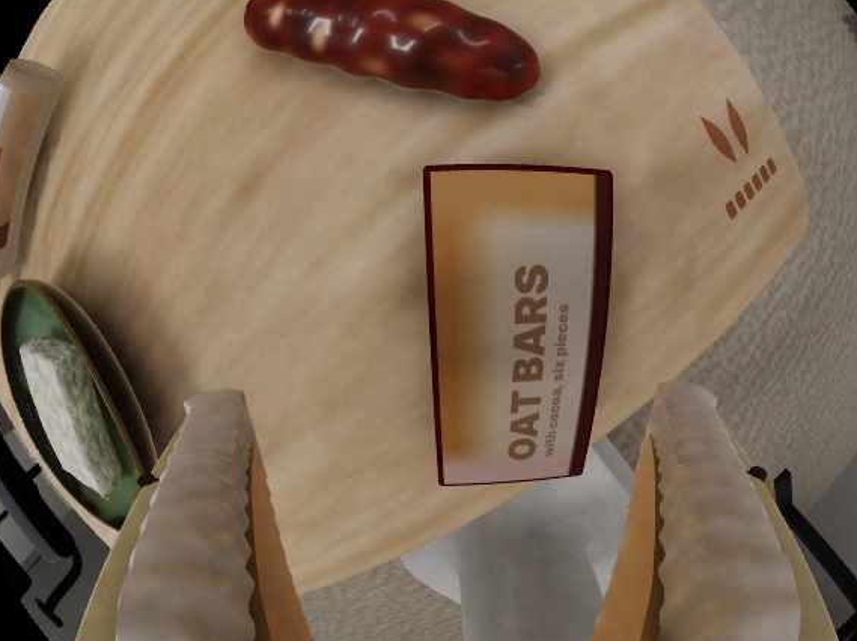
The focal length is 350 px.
Along the approach axis only, how far from the fingertips to the small box at (532, 423)? Tell me briefly. Answer: 2.9 cm ahead.
Across and up/down, how far is the dark red lumpy cylinder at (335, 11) from where the TCP is pointing? Tell me briefly. Answer: Just 4.2 cm to the left and 13.6 cm up.
If the end effector should aim straight at the spot at pixel (289, 504), what in-plane move is needed? Tell me briefly. Answer: 10.3 cm to the left and 11.4 cm down.
Test item: indicate whether the spot at pixel (70, 361) is located left or right of the gripper. Tell me briefly. Answer: Hmm, left.
